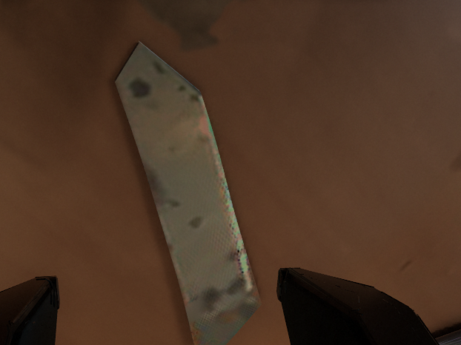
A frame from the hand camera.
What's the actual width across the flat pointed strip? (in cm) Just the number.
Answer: 1.8
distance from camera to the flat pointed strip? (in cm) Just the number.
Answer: 14.3
